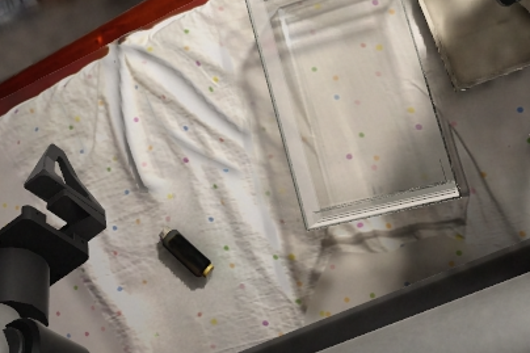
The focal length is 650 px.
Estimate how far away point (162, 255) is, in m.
0.718
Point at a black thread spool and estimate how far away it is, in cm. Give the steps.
Pixel: (173, 238)
Edge pixels: (162, 231), (209, 274)
Span in pixels = sqrt((209 - 162)^2 + (274 - 231)^2) = 64 px
Actual span ≈ 6.8 cm
Distance from the camera = focal length * actual span / span in pixels = 650 * 6.8 / 64 = 69.1 cm
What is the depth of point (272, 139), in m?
0.685
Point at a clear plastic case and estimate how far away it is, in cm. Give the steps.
Pixel: (308, 37)
Edge pixels: (274, 108), (422, 64)
Span in pixels = sqrt((422 - 274)^2 + (108 - 64)^2) = 154 px
Actual span ≈ 13.6 cm
Distance from the camera = focal length * actual span / span in pixels = 650 * 13.6 / 154 = 57.4 cm
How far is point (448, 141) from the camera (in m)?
0.629
